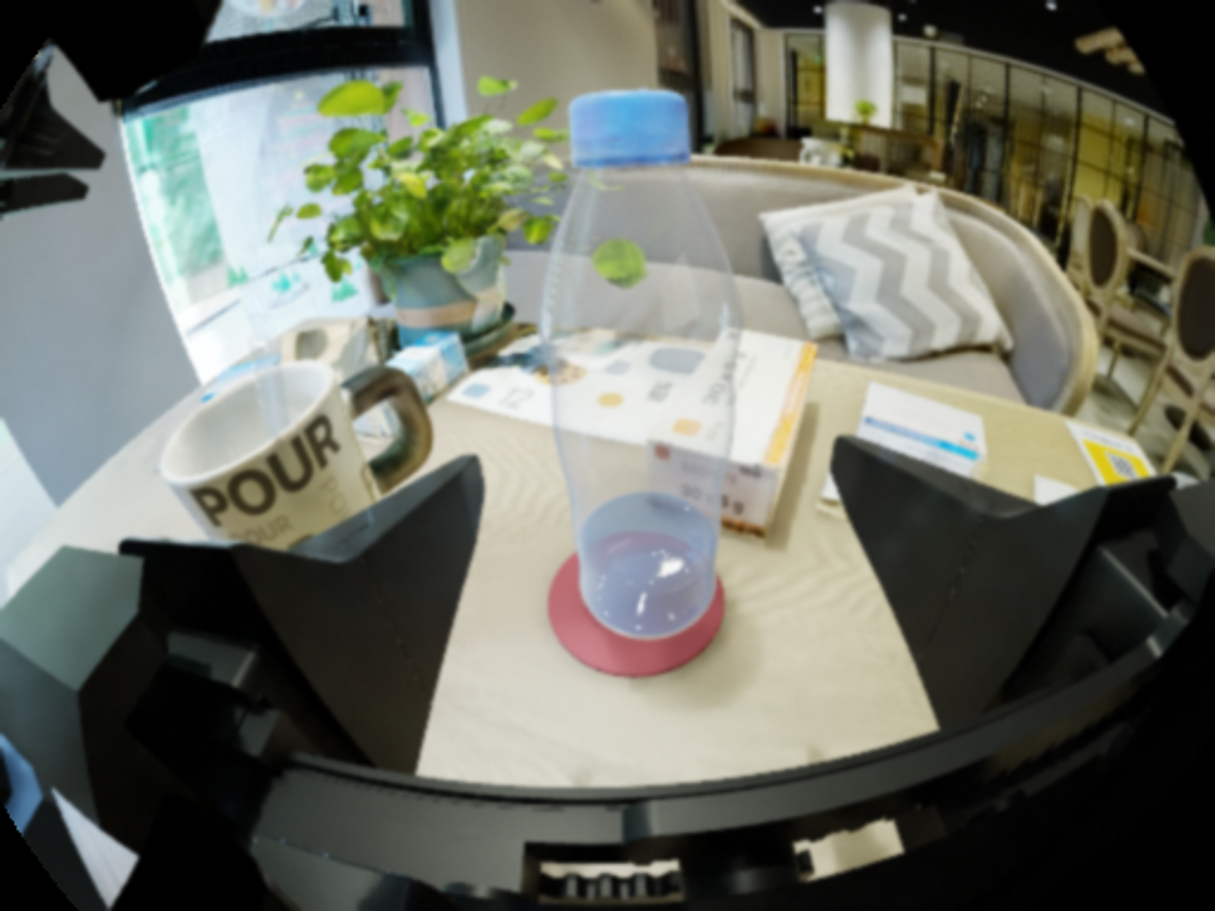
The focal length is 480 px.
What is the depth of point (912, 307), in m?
0.828
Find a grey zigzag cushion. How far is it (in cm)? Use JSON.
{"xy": [891, 283], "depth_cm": 84.4}
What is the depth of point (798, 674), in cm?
19.6
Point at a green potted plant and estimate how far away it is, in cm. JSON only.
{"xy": [456, 259], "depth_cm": 39.4}
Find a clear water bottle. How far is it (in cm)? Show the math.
Location: (639, 475)
Opposite edges: (550, 400), (735, 400)
Apparent span = 735 - 550 = 185 px
Actual span ≈ 5.9 cm
Depth = focal length * actual span / apparent span = 480 * 5.9 / 185 = 15.3 cm
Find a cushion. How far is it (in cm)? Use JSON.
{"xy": [798, 281], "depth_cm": 104.6}
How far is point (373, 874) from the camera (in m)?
0.014
